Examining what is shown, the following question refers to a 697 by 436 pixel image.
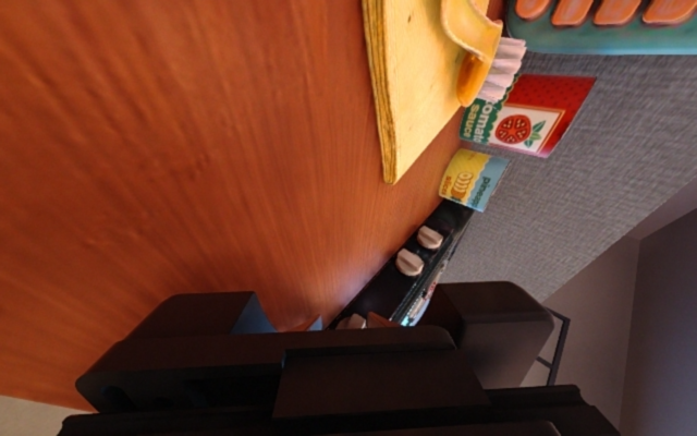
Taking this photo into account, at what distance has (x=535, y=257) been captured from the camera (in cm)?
33.1

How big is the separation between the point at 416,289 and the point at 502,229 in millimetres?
246

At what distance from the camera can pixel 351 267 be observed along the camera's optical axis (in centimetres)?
15.9

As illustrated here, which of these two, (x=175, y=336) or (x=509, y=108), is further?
(x=509, y=108)

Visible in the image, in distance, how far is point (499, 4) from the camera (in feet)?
0.516

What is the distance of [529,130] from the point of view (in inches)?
7.01

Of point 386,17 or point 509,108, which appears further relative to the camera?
point 509,108

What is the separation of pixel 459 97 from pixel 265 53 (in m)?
0.123

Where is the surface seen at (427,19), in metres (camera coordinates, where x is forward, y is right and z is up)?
(0.083, 0.032, 0.081)

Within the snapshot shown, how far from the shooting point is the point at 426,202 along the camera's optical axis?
247 mm

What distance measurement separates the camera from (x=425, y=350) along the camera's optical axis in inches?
1.33

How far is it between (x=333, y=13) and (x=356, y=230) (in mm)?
105

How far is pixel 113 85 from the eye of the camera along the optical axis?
1.48 inches

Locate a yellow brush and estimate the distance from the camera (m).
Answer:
[471,32], 0.100 m

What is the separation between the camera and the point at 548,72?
229 millimetres

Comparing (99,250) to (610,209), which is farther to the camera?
(610,209)

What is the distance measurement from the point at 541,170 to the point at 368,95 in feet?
1.019

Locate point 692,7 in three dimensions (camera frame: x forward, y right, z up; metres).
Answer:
(0.114, 0.193, 0.118)
